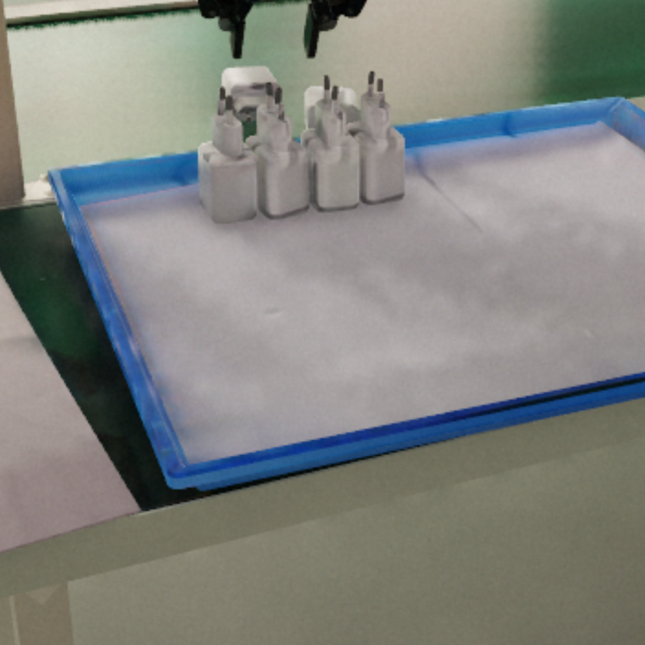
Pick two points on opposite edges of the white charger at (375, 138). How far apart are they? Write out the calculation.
True size ≈ 7.4 cm
Edge pixels: (367, 91), (388, 203)
Size in the image = √((388 − 367)² + (203 − 91)²) = 114 px
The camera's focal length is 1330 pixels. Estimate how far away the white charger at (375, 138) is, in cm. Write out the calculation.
Distance from the camera = focal length × true size ÷ size in the image = 1330 × 7.4 ÷ 114 = 86.3 cm
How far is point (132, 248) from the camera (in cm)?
80.5
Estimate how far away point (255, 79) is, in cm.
102.5
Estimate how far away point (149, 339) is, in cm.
70.7
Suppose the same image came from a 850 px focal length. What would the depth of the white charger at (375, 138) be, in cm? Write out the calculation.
Distance from the camera = focal length × true size ÷ size in the image = 850 × 7.4 ÷ 114 = 55.2 cm
